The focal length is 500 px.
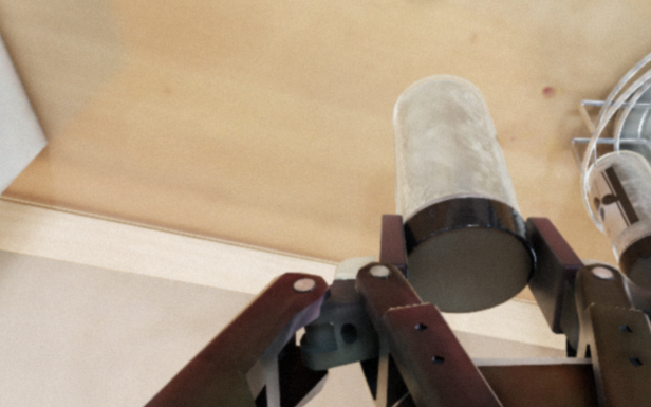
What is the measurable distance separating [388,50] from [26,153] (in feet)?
0.812

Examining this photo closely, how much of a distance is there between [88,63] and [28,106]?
0.056m

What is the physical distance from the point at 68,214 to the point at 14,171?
0.072 metres

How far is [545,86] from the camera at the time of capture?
0.303 metres

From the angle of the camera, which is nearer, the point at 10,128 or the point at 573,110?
the point at 573,110

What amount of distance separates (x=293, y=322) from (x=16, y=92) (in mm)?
317

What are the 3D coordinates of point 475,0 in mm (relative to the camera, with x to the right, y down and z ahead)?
(86, -117, 274)

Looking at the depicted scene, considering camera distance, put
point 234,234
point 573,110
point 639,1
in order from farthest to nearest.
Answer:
point 234,234 > point 573,110 > point 639,1

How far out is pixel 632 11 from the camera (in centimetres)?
26.3

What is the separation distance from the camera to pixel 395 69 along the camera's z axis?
31.0cm

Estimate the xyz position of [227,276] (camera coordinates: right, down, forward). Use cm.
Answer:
(-7.2, 5.5, 41.1)

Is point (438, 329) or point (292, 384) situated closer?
point (438, 329)

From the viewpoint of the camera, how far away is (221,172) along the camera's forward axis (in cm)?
38.7

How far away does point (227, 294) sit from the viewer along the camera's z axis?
0.403 metres

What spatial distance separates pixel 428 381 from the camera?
83mm

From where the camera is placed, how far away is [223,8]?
301 millimetres

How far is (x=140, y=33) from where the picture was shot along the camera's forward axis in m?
0.320
